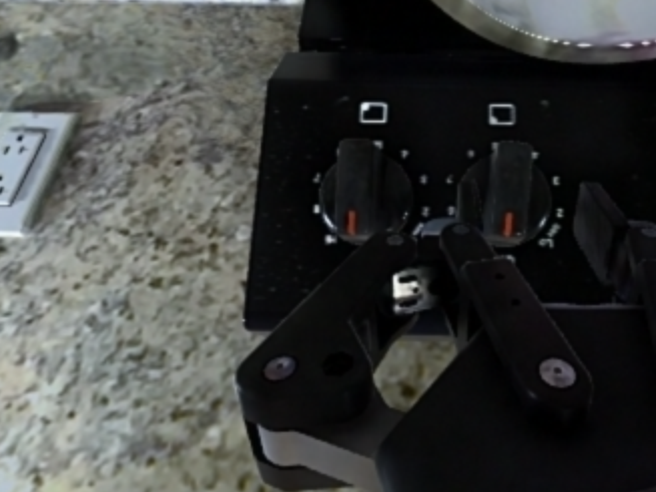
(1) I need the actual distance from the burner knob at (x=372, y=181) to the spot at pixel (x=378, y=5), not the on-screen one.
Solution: about 17.3 centimeters
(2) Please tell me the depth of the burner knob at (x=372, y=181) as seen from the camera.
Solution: about 20.3 centimeters
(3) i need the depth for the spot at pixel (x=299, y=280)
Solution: about 24.6 centimeters
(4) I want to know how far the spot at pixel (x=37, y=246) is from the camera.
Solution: about 41.8 centimeters
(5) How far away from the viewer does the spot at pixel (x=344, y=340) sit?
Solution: about 8.7 centimeters
